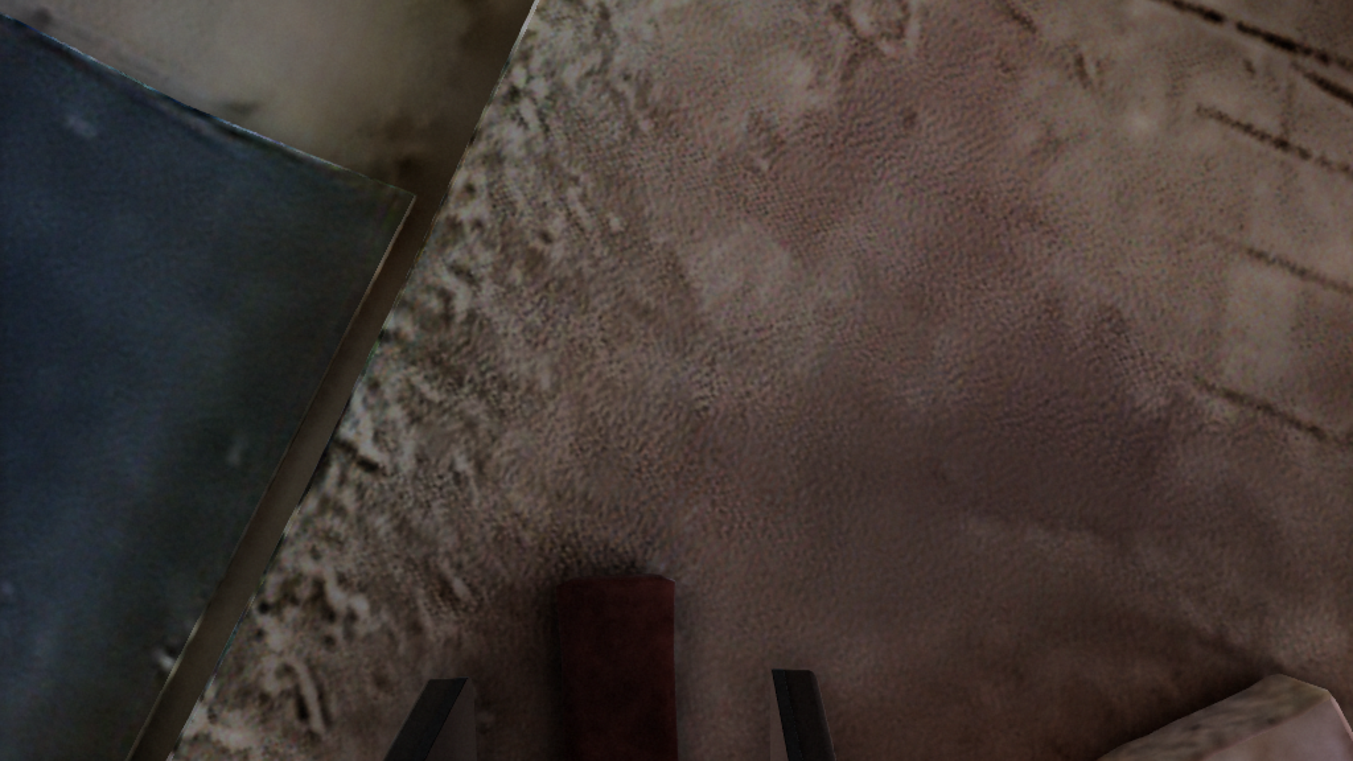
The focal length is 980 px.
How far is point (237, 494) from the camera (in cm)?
19.4
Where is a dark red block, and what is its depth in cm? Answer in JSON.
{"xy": [634, 620], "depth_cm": 15.8}
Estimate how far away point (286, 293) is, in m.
0.198
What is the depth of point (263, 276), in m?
0.198
